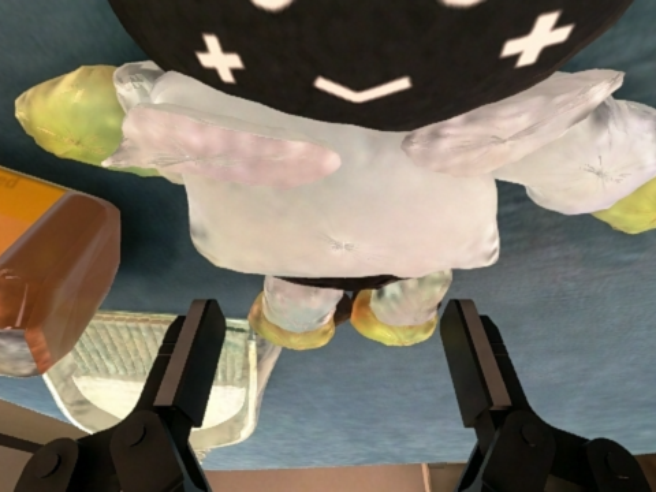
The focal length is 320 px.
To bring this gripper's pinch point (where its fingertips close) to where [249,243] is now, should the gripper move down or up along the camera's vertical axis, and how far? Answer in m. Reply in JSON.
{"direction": "up", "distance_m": 0.021}

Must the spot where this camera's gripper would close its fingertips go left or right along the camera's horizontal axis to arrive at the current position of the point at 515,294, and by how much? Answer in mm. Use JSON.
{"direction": "right", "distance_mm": 104}

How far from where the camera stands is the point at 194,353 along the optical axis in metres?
0.098

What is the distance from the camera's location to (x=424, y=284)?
0.118 metres

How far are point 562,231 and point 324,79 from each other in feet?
0.460

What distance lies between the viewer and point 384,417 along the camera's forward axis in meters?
0.335

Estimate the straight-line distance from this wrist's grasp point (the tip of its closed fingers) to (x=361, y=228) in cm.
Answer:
5.6

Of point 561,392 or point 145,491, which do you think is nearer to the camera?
point 145,491

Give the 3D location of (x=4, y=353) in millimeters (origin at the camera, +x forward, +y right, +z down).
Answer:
(100, -101, 33)

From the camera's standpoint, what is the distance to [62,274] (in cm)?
10.2

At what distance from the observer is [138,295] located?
0.608 ft

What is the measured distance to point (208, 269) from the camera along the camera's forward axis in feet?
0.548

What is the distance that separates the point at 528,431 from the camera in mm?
79

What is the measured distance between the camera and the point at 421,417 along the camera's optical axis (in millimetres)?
333

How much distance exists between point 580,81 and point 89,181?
160 millimetres

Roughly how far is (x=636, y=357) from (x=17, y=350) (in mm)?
349

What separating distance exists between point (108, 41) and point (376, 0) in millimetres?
91

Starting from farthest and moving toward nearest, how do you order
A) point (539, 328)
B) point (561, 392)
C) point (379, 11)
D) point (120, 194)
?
point (561, 392), point (539, 328), point (120, 194), point (379, 11)

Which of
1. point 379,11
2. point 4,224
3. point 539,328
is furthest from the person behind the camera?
point 539,328

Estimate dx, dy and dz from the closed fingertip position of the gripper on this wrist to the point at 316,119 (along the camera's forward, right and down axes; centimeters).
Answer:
(-6.1, -0.4, -4.6)

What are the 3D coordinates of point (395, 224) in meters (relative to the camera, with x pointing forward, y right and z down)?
(0.075, 0.016, -0.005)

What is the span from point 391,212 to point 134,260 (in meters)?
0.146

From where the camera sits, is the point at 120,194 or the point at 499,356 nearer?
the point at 499,356

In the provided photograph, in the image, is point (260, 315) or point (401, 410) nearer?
point (260, 315)

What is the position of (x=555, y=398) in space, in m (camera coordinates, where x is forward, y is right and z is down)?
(0.286, 0.210, 0.140)

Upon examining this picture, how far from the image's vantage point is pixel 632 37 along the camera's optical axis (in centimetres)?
8.8

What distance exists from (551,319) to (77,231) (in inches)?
9.61
